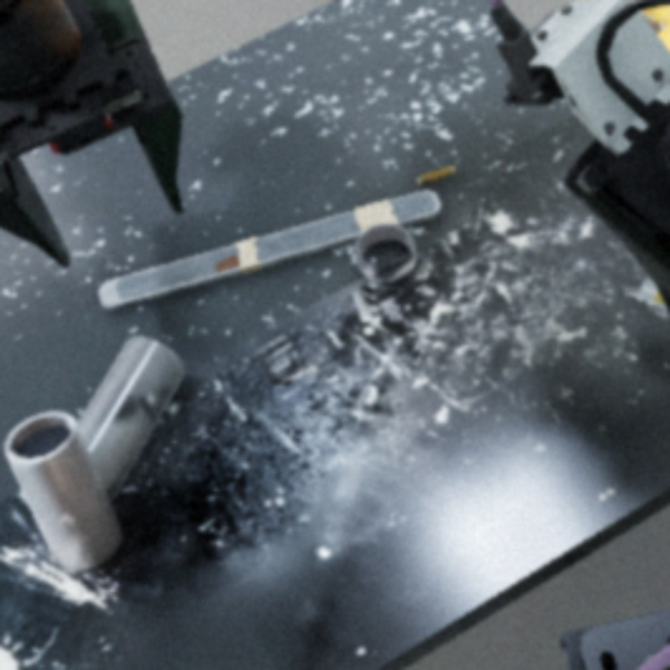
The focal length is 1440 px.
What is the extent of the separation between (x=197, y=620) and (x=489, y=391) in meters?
0.187

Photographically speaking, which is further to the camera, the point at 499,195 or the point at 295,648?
the point at 499,195

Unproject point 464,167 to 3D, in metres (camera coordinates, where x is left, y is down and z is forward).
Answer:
(-0.076, -0.098, 0.836)

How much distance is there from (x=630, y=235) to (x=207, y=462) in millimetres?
244

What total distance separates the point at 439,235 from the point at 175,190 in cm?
15.9

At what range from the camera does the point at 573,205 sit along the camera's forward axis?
80.8cm

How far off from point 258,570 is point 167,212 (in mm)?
247

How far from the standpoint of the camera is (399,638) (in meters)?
0.666

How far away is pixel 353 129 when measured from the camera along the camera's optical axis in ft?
2.847

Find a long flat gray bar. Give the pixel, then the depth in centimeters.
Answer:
(127, 295), 80.6 centimeters

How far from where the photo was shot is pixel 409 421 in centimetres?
73.6

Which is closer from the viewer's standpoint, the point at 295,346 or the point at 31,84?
the point at 31,84

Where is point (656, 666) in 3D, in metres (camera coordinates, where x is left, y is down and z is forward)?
(-0.119, 0.122, 0.537)

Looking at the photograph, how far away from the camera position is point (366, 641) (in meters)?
0.667

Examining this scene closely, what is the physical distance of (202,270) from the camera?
31.85 inches

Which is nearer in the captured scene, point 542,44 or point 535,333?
point 542,44

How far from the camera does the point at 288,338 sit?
2.540 ft

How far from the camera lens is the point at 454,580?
26.75 inches
